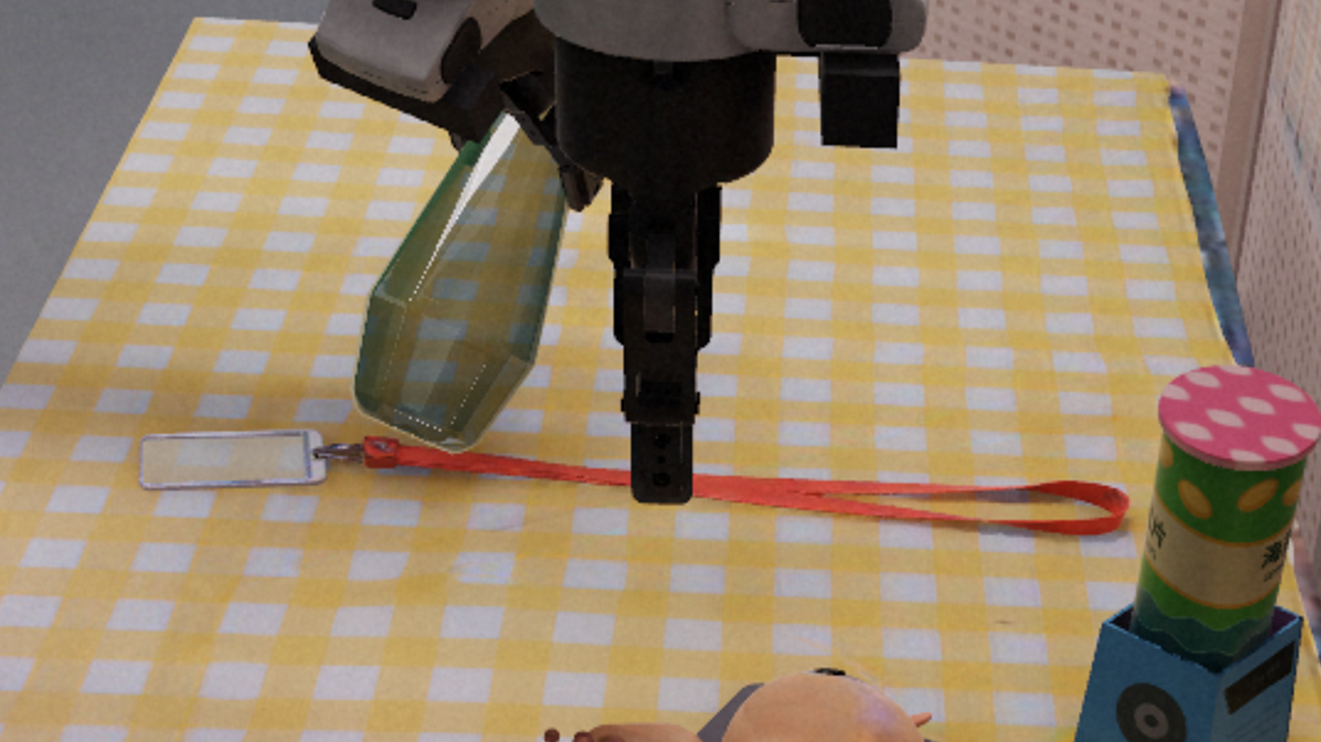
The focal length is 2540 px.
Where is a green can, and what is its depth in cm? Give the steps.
Position in the image: (1194, 575)
Edge pixels: (1143, 544), (1283, 568)
Size in pixels = sqrt((1283 - 1143)^2 + (568 - 544)^2) = 142 px
Actual size: about 6.4 cm
Distance from the camera = focal length * actual size / size in pixels = 2540 * 6.4 / 142 = 114.5 cm
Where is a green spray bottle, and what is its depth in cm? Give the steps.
Position in the image: (491, 210)
Edge pixels: (400, 241), (541, 334)
Size in pixels = sqrt((541 - 400)^2 + (334 - 241)^2) = 169 px
Actual size: about 8.7 cm
Distance from the camera = focal length * actual size / size in pixels = 2540 * 8.7 / 169 = 130.8 cm
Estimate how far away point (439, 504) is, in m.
1.381
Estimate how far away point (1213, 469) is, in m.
1.093
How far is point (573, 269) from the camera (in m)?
1.622
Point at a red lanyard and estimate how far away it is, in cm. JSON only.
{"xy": [306, 457], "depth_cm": 140.3}
